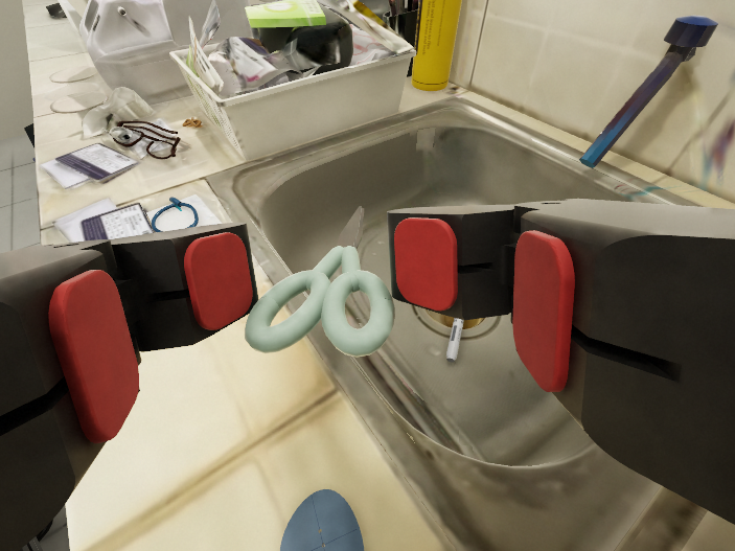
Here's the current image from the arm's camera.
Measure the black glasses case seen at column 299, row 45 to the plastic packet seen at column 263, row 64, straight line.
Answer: Close to 4.7 centimeters.
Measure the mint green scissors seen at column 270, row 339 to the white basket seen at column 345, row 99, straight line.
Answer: Close to 39.0 centimeters.
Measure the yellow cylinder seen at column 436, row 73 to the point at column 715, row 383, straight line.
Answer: Close to 58.7 centimeters.
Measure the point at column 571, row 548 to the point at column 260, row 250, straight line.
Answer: Close to 28.6 centimeters.
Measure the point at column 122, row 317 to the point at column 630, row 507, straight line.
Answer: Close to 25.3 centimeters.
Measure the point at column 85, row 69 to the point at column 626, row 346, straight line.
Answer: Close to 88.0 centimeters.
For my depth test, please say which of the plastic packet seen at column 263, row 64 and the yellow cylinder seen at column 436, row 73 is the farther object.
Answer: My answer is the yellow cylinder.
